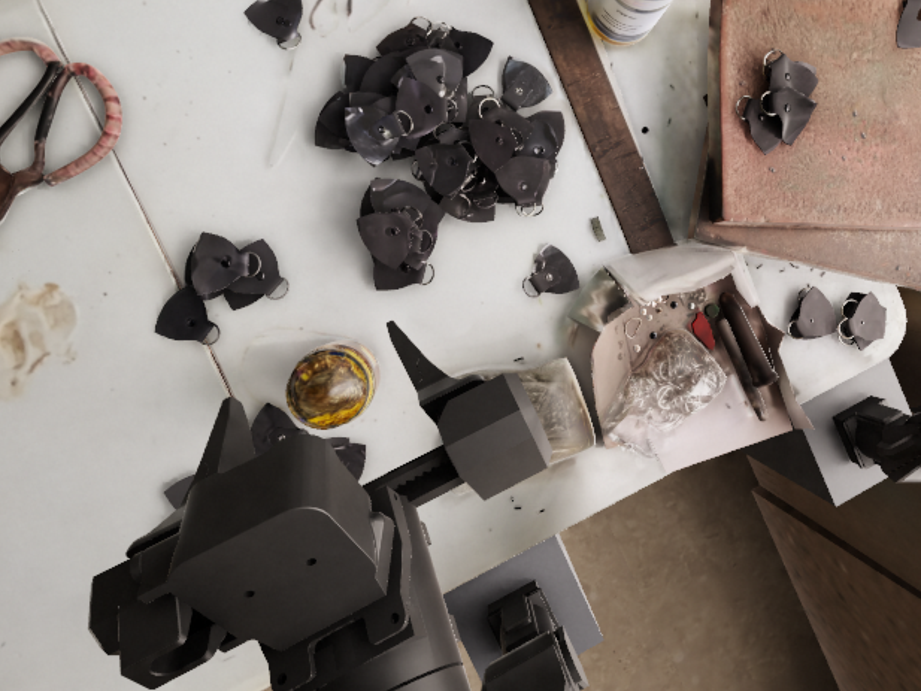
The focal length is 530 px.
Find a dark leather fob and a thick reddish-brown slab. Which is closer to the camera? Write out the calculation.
Dark leather fob: pixel (385, 197), depth ≈ 52.5 cm
Thick reddish-brown slab: pixel (869, 112), depth ≈ 58.9 cm
Compare the depths: 52.5 < 58.9
Answer: dark leather fob
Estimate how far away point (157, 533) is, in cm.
21.3
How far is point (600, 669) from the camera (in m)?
1.349
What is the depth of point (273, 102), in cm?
55.4
